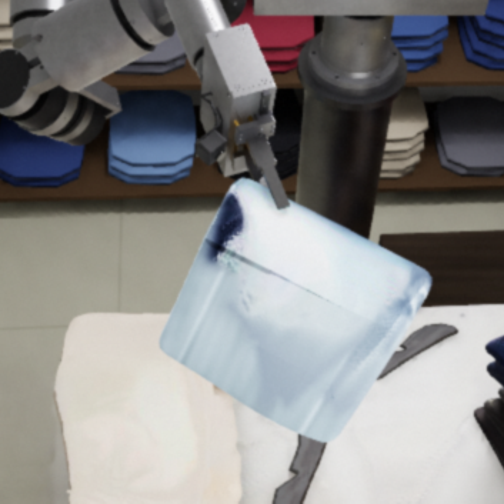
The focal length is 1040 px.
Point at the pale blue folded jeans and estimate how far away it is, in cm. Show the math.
Position in the image: (299, 360)
Edge pixels: (192, 264), (385, 364)
Size in the image = √((385 - 192)² + (364 - 264)²) = 217 px
Real size ≈ 19.7 cm
Distance from the camera = focal length × real size / size in the image = 1040 × 19.7 / 217 = 94.4 cm
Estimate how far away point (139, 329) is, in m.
1.40
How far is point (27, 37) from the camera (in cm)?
122.4
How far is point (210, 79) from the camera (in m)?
0.99
